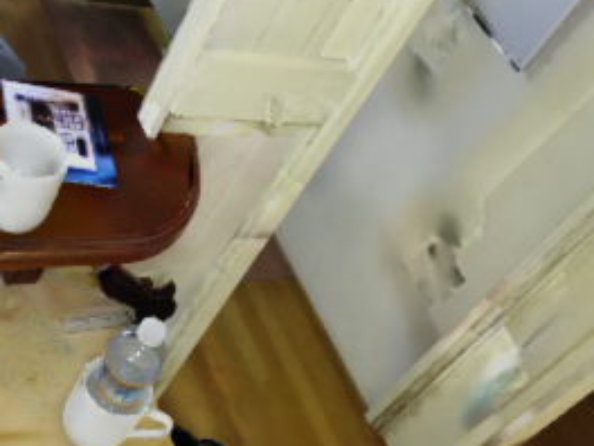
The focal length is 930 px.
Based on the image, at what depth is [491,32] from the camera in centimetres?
225.7

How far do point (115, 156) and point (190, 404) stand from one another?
50.88 inches

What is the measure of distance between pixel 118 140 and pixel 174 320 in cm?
53.3

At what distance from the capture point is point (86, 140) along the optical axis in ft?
3.71

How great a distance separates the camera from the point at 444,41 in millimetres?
2385

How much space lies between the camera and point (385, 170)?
2544 mm

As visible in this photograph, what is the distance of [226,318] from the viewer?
2580 mm

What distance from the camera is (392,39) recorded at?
1249 millimetres

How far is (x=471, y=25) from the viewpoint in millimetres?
2320

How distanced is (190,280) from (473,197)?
990mm

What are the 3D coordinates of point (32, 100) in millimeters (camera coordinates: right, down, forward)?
(-328, -153, 1135)

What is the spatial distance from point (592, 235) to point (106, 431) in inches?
53.85

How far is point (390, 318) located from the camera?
2535mm

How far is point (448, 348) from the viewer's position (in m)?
2.34

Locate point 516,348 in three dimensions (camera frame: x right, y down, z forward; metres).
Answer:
(0.499, 0.292, 2.214)

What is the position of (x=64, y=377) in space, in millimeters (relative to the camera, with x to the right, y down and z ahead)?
(-279, 184, 1076)
